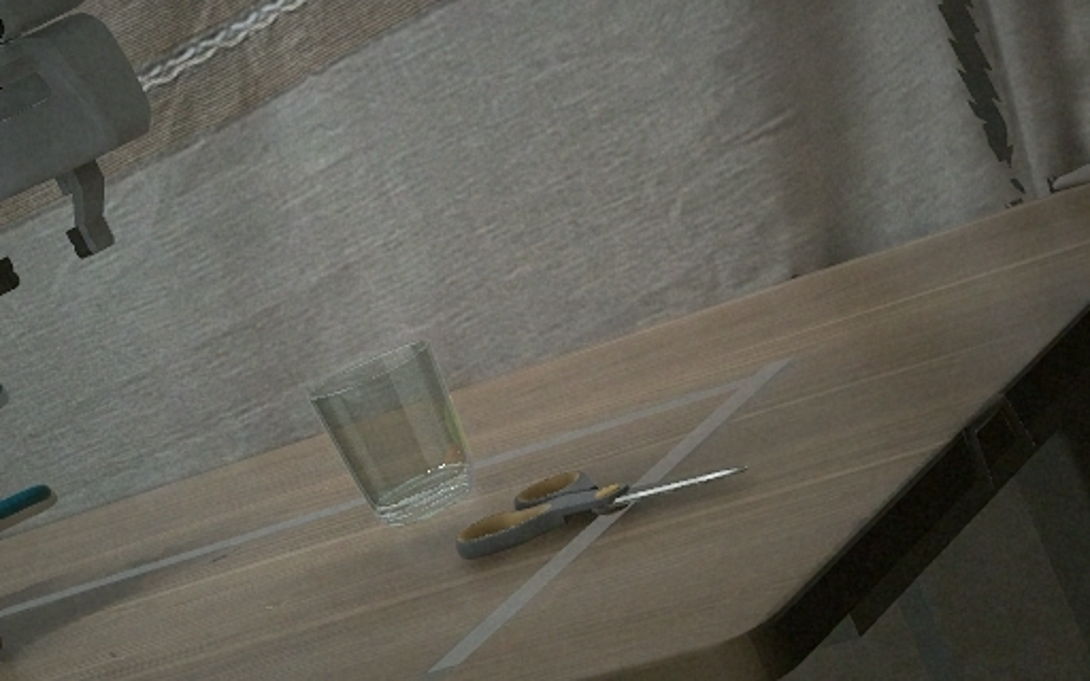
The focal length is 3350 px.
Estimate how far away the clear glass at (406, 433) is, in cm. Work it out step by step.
True size ~ 7.1 cm
Opposite edges: (345, 464), (455, 409)
Size in the image = sqrt((455 - 345)**2 + (464 - 409)**2) = 123 px
Distance from the camera = focal length * true size / size in the image = 3350 * 7.1 / 123 = 193.4 cm
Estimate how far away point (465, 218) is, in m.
2.275
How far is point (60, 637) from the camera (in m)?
2.070
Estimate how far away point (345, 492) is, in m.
2.124
